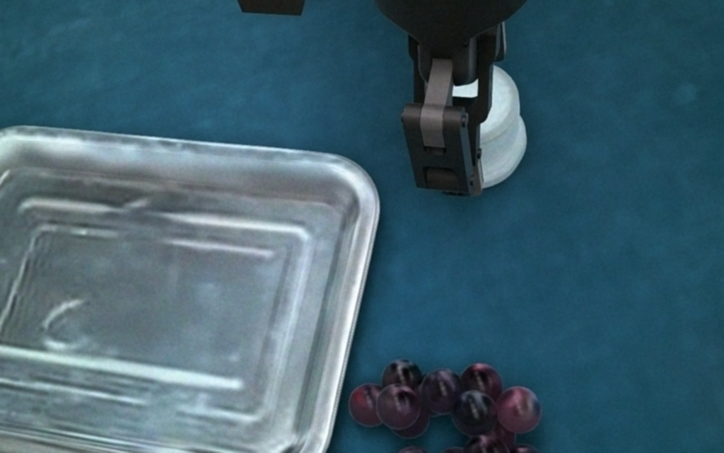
Along the camera's viewing axis, the surface at (259, 319) is five hundred forty-seven millimetres out.
The z-distance from the camera to the surface at (7, 161) is six hundred sixteen millimetres.
The surface at (143, 389) has a depth from the camera of five hundred forty millimetres.
From the lens, the surface at (233, 158) is about five hundred seventy-seven millimetres away.
Relative to the camera, the surface at (275, 420) sits at a depth of five hundred twenty millimetres.
The surface at (353, 282) has a depth from the camera of five hundred twenty-nine millimetres.
The segment joining the surface at (143, 389) and the surface at (353, 282) has a length of one hundred twenty-three millimetres.
